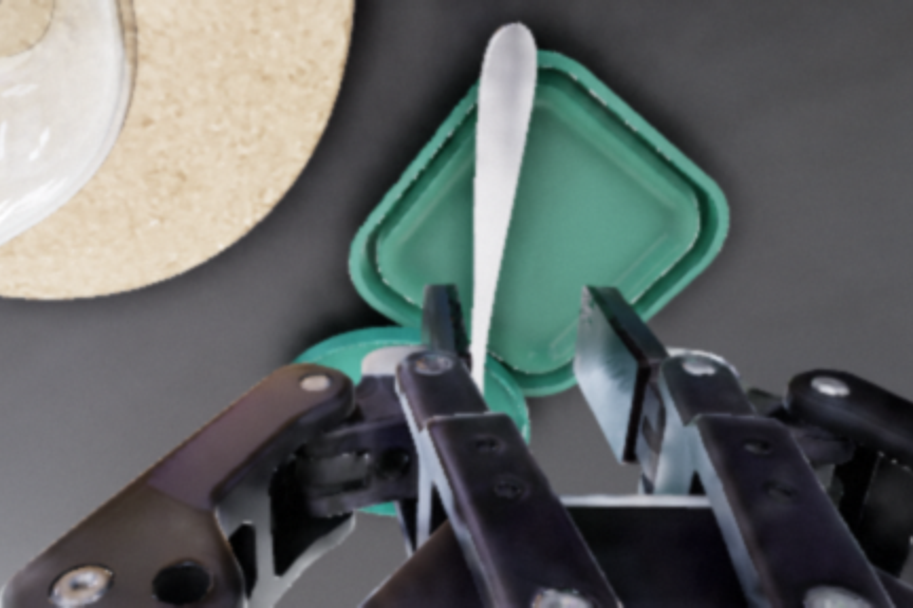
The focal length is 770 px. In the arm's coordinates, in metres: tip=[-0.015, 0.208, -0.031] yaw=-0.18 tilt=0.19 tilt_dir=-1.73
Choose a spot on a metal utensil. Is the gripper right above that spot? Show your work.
Metal utensil: at (518, 53)
Where the gripper would land: (491, 230)
Gap right in the image ≈ 0.003 m
Gap up in the image ≈ 0.047 m
Image right, in the arm's axes = (cos(yaw), sin(yaw)) = (cos(-0.18), sin(-0.18)) = (0.984, -0.179)
Image up, in the arm's axes = (-sin(yaw), cos(yaw)) = (0.179, 0.984)
Move = gap right × image right + gap up × image up = 0.003 × (0.984, -0.179) + 0.047 × (0.179, 0.984) = (0.011, 0.046) m
Goal = tip + move = (-0.015, 0.208) + (0.011, 0.046) = (-0.004, 0.254) m
Distance to move = √(0.011² + 0.046²) = 0.047 m
Lined up (within 0.02 m)? 0.047 ≥ 0.02, so no
